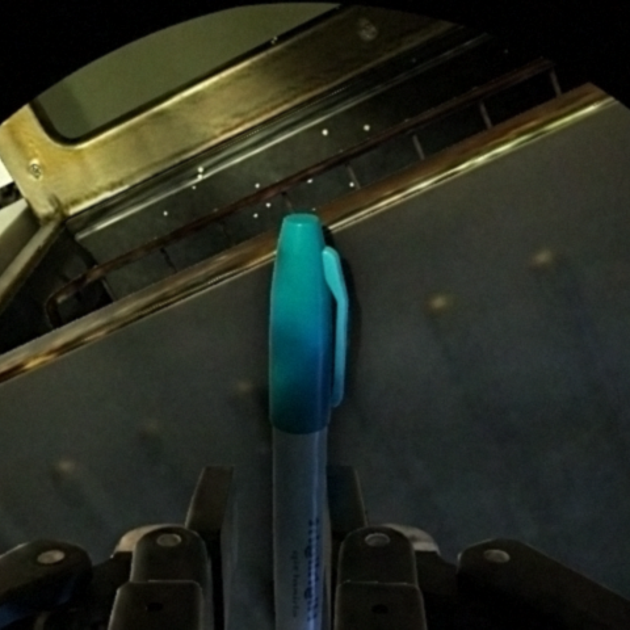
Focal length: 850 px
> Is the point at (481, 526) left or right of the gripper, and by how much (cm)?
right by 5.8 centimeters
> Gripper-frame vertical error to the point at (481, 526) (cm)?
down by 3.0 centimeters
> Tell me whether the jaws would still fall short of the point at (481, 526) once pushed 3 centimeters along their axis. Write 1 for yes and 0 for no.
1
